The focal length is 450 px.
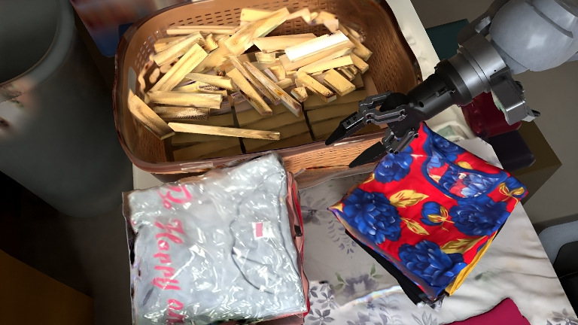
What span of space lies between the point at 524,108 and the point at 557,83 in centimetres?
162.9

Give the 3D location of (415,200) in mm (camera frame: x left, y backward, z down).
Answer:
(-226, -815, 68)

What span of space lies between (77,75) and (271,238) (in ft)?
2.960

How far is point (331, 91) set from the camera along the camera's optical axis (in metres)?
0.950

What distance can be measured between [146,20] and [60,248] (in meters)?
1.126

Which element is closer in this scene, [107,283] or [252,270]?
[252,270]

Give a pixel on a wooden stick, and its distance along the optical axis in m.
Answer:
[276, 134], 0.887 m

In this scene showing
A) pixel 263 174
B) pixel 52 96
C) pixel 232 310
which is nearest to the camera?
pixel 232 310

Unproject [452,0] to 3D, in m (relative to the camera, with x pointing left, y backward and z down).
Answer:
(-0.789, -2.190, -0.781)

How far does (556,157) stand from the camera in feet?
4.273

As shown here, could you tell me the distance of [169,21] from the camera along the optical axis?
0.943 m

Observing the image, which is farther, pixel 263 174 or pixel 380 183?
pixel 380 183

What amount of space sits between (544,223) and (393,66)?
80.9 cm

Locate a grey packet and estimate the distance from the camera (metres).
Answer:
[190, 229], 0.692 metres

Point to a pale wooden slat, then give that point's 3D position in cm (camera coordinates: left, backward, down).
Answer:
[322, 68], at (-7.0, -94.4, -19.5)

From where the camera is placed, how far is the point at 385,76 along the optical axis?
0.934 metres

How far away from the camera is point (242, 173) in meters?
0.723

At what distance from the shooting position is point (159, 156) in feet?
3.049

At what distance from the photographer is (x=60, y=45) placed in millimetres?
1150

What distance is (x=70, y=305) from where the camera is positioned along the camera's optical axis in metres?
1.406

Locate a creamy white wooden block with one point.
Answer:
(298,49)
